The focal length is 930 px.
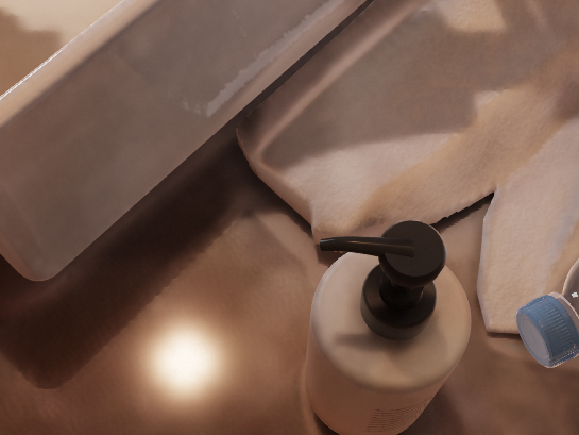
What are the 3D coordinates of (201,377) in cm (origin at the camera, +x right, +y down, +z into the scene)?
(-4.4, 8.0, 46.4)

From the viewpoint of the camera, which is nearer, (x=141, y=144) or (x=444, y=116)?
(x=141, y=144)

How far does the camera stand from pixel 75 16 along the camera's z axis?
49.4 centimetres

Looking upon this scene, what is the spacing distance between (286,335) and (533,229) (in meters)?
0.142

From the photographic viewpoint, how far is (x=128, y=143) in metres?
0.433

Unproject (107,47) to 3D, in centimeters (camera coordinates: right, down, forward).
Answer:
(-7.0, -6.6, 36.0)

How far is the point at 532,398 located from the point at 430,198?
113mm

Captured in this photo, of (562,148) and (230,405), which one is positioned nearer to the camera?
(230,405)

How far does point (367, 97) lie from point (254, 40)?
0.066 metres

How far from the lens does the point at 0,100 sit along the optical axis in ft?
1.123

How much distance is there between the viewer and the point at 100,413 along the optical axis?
0.455m

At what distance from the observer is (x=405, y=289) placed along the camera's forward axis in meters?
0.332

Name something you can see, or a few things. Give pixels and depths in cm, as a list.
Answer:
- white soap dispenser (378, 392): 35.6 cm

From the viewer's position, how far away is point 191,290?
48.2 cm

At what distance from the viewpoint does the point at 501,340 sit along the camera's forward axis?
476mm

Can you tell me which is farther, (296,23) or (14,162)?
(296,23)

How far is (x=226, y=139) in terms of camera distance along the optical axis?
1.705ft

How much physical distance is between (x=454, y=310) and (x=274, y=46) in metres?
0.194
